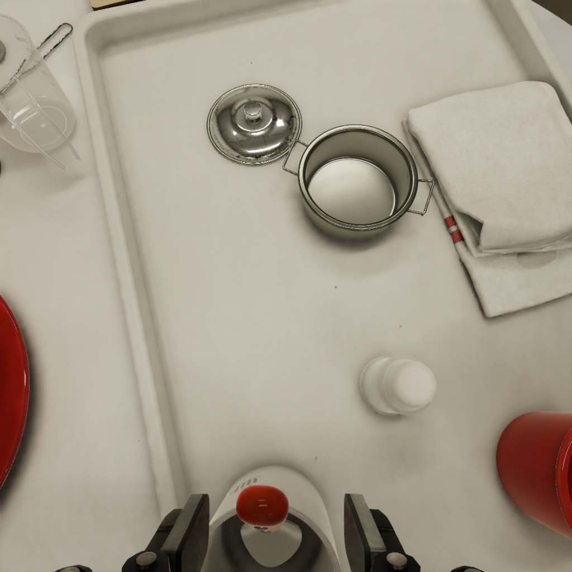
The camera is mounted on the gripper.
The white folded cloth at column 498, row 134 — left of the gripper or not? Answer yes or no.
No
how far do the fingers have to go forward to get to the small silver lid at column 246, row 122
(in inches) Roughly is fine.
Roughly 8 in
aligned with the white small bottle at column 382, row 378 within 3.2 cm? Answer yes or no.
No
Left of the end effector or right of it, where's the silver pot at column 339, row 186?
Right
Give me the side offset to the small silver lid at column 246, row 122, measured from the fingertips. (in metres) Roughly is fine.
0.03 m left
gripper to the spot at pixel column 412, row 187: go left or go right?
Right
